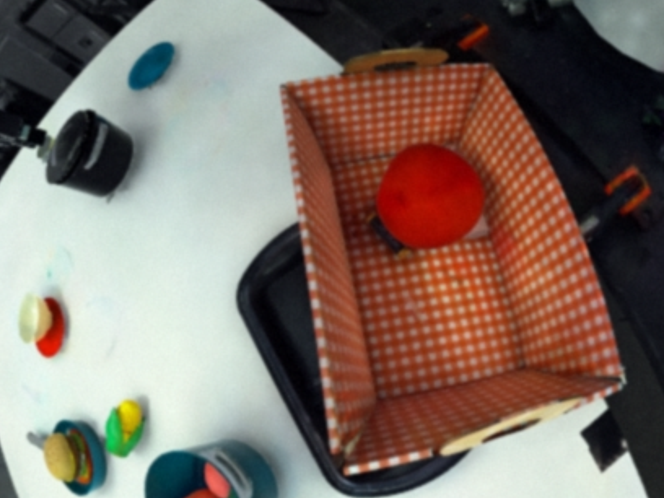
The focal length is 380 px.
depth to the blue frying pan near column 75, row 485:
0.380 m
distance from camera to the large red toy fruit near column 445, row 183:
0.238 m
sensor-to-point at column 28, row 191 distance:
0.586 m
camera-nearest of the point at column 495, row 311 and the point at column 366, row 161:
The point at column 495, row 311
the point at column 228, row 393 range from camera:
0.361 m
front-most of the point at column 174, row 59, the point at column 415, row 77:
The point at column 415, row 77
line length the point at column 174, row 59 to the large red toy fruit near column 445, row 183:
0.497 m
